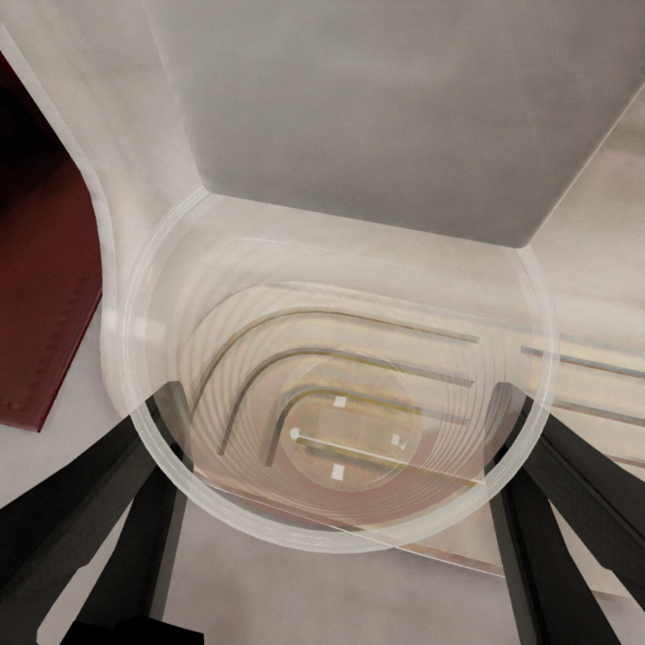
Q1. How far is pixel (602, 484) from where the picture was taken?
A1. Roughly 2.9 inches from the viewpoint.

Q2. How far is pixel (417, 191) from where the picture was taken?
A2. Roughly 2.1 inches from the viewpoint.

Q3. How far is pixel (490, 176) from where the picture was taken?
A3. Roughly 1.9 inches from the viewpoint.

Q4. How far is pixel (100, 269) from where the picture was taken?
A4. Roughly 8.0 inches from the viewpoint.

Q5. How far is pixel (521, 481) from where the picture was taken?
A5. Roughly 4.0 inches from the viewpoint.

